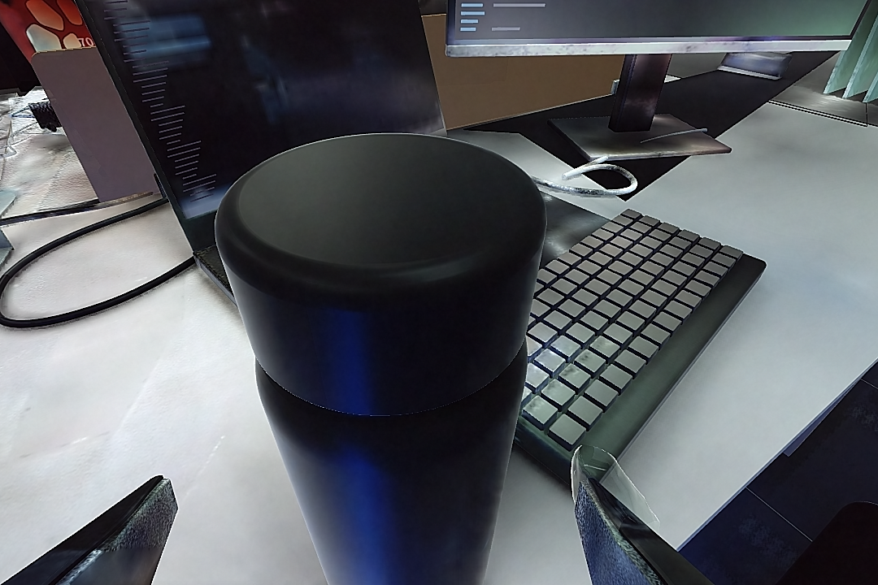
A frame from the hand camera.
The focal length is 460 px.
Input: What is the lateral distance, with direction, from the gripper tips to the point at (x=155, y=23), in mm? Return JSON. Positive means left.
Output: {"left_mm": 202}
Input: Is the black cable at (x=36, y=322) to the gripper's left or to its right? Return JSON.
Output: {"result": "left"}
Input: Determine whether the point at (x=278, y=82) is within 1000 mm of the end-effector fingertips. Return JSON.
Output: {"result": true}
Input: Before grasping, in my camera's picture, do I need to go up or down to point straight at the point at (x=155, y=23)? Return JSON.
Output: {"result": "up"}
